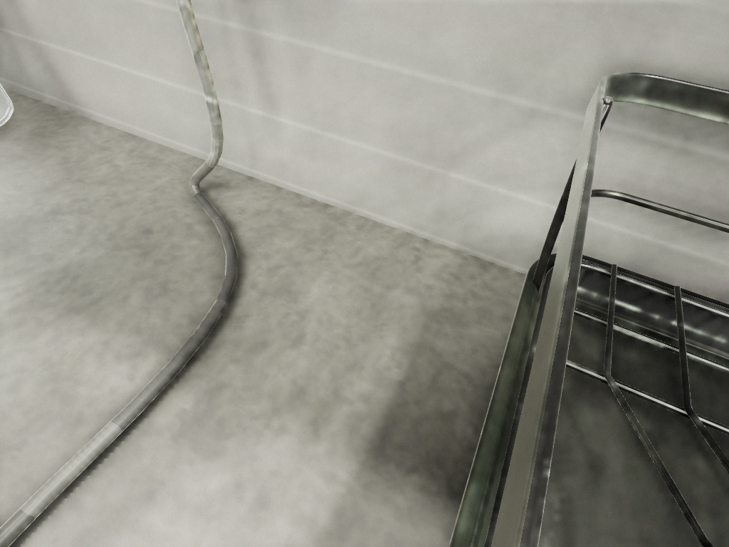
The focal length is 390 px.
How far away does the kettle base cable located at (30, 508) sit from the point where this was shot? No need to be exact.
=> 0.14 metres
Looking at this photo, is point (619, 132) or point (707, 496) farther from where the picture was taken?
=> Point (619, 132)
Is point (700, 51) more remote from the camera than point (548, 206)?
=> No
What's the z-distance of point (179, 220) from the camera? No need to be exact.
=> 0.26 metres
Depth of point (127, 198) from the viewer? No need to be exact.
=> 0.27 metres
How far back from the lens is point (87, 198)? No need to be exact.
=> 0.27 metres
